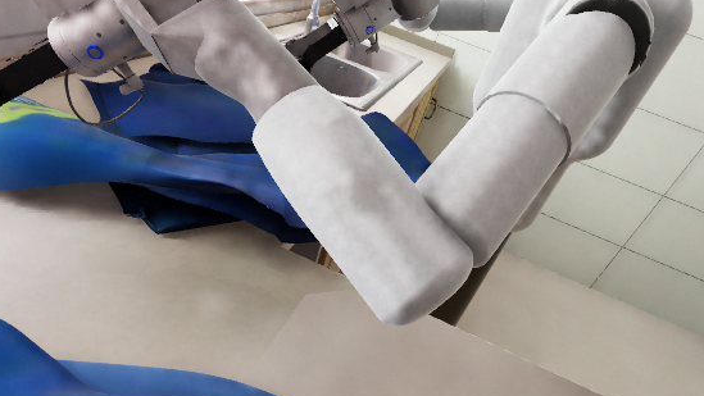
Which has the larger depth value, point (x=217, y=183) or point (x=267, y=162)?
Point (x=217, y=183), by depth.

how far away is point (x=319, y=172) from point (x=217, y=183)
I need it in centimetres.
They're about 29.1 centimetres apart.

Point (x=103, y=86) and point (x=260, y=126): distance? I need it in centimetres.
It comes to 67.6 centimetres.

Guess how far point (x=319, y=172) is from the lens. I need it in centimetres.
It's about 32.2 centimetres away.

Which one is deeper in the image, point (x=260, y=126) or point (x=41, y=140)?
I'd go with point (x=41, y=140).

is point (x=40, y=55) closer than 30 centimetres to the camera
no

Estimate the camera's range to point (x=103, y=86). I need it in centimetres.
That's 87.4 centimetres.

